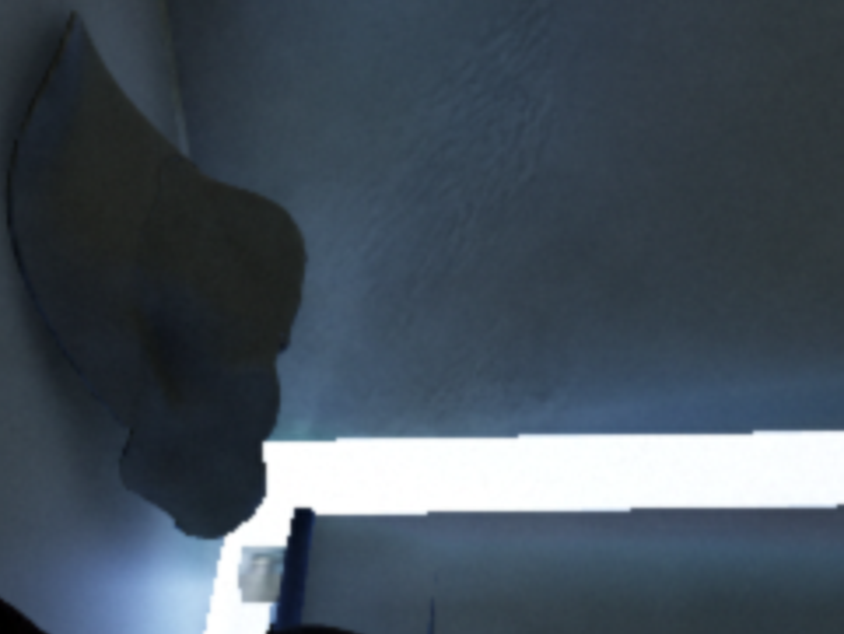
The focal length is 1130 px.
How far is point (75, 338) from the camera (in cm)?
43.4
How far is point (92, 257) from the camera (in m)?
0.436
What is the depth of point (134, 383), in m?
0.455
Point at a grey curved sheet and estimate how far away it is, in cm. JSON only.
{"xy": [159, 338], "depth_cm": 46.7}
